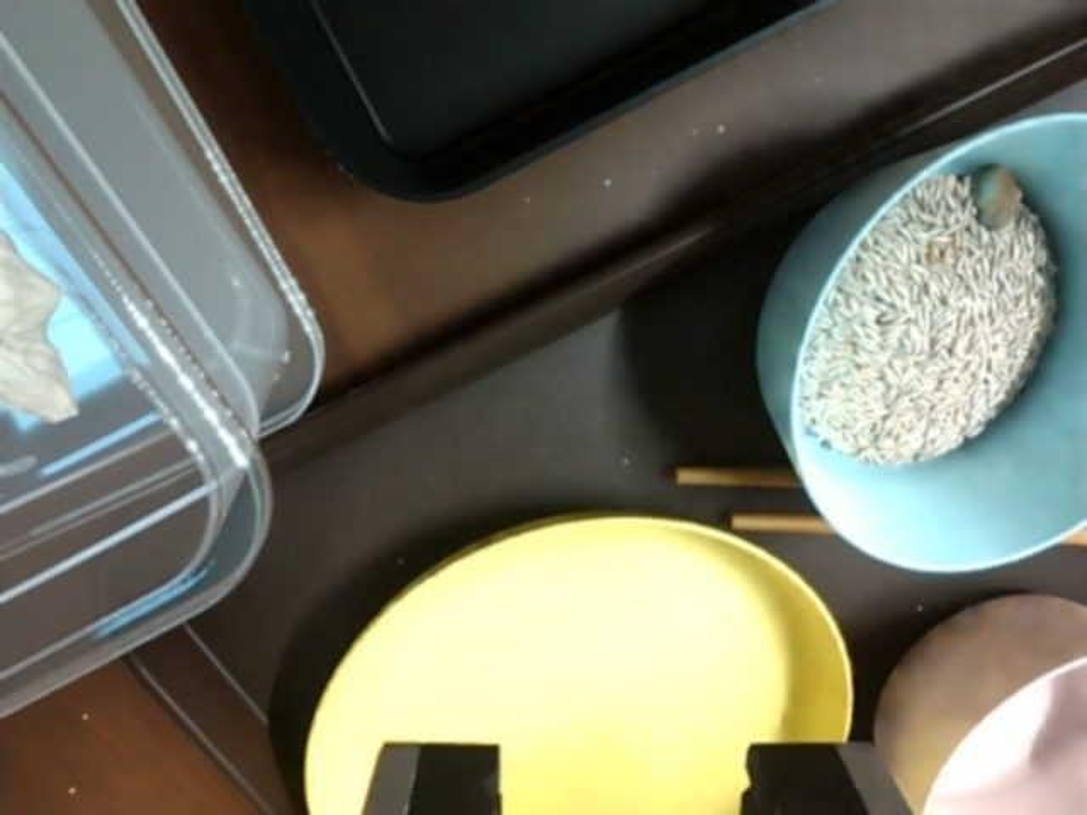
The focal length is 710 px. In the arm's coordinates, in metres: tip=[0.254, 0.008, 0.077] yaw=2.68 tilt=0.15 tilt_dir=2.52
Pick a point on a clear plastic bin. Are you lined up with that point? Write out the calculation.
Clear plastic bin: at (182, 318)
Spot straight below the gripper: (512, 413)
Offset right in the picture ≈ -0.063 m
Offset up in the picture ≈ 0.049 m
Picture right, in the arm's axes = (cos(yaw), sin(yaw)) = (cos(2.68), sin(2.68)) = (-0.895, 0.445)
Picture up, in the arm's axes = (-sin(yaw), cos(yaw)) = (-0.445, -0.895)
Move = offset right * picture right + offset up * picture up = -0.063 * (-0.895, 0.445) + 0.049 * (-0.445, -0.895) = (0.035, -0.072) m
New position = tip + move = (0.254, 0.008) + (0.035, -0.072) = (0.289, -0.064) m
Distance to move = sqrt(0.035^2 + (-0.072)^2) = 0.080 m
Lined up (within 0.02 m)? 0.080 >= 0.02, so no
